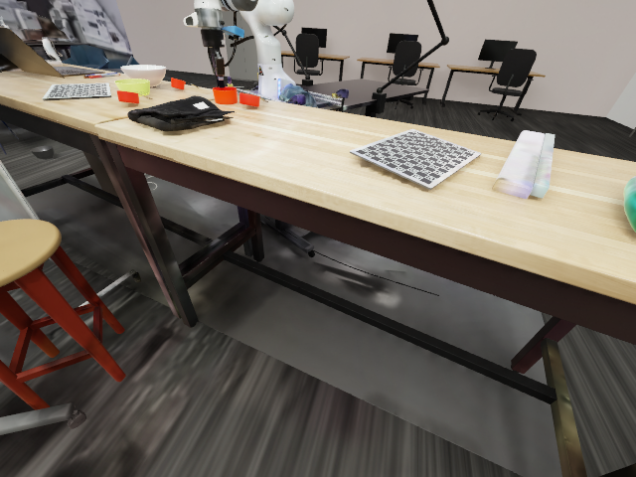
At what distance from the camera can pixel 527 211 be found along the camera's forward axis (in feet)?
1.563

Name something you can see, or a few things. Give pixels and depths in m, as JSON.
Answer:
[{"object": "checkered board", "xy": [431, 159], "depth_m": 0.616}, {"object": "laptop", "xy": [26, 62], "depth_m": 1.270}, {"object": "red measuring cup", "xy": [219, 96], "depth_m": 0.994}, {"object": "white bowl", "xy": [143, 71], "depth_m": 1.101}, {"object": "black folded cloth", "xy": [178, 114], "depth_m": 0.709}]

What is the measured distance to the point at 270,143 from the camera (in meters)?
0.694

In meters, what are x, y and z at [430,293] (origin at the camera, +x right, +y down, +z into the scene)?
(0.647, 0.316, 1.536)

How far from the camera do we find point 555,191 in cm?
54.8

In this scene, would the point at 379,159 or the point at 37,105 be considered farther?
the point at 37,105

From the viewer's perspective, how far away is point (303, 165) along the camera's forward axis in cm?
59.0

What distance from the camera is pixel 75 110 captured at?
849 millimetres

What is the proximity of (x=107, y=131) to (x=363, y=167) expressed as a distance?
699 millimetres

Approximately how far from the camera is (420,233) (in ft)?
1.477

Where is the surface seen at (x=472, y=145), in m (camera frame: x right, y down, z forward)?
(0.439, -0.264, 0.760)

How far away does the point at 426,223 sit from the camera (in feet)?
1.431

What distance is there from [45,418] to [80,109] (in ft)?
3.389

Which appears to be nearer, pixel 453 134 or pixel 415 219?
pixel 415 219

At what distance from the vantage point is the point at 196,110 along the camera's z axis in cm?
77.8

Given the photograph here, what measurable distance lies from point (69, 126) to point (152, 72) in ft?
1.489

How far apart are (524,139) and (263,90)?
3.492ft

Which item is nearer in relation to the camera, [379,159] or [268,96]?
[379,159]
